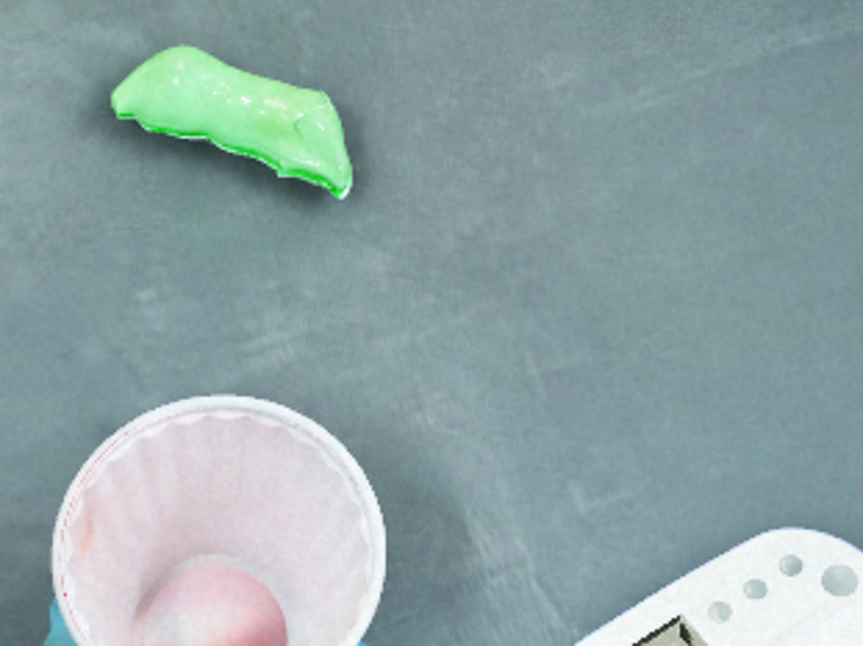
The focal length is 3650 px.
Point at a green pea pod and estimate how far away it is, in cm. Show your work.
Pixel: (284, 131)
Opposite edges: (130, 72), (343, 145)
Apparent size = √((343 − 130)² + (145 − 72)²) = 225 px
Actual size ≈ 7.8 cm
Distance from the camera = focal length × actual size / apparent size = 3650 × 7.8 / 225 = 126.5 cm
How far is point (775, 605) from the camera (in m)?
1.204
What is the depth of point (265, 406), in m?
1.134
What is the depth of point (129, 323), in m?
1.259
